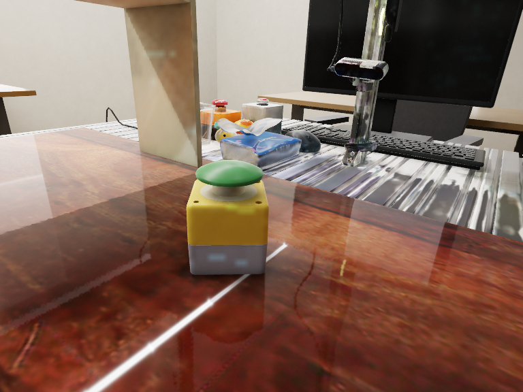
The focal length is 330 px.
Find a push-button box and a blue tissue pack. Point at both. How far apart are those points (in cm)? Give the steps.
Push-button box: pixel (229, 241), depth: about 28.0 cm
Blue tissue pack: pixel (272, 148), depth: about 60.9 cm
Offset in the image plane: about 13.6 cm
Depth offset = 60.9 - 28.0 = 32.9 cm
Distance = sqrt(offset in the image plane^2 + depth offset^2) = sqrt(13.6^2 + 32.9^2) = 35.6 cm
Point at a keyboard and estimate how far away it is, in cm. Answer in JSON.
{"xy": [456, 158], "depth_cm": 64.3}
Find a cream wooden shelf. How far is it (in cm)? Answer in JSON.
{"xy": [173, 27], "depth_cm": 51.7}
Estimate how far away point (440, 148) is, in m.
0.71
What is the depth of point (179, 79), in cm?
54.3
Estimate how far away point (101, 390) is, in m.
0.19
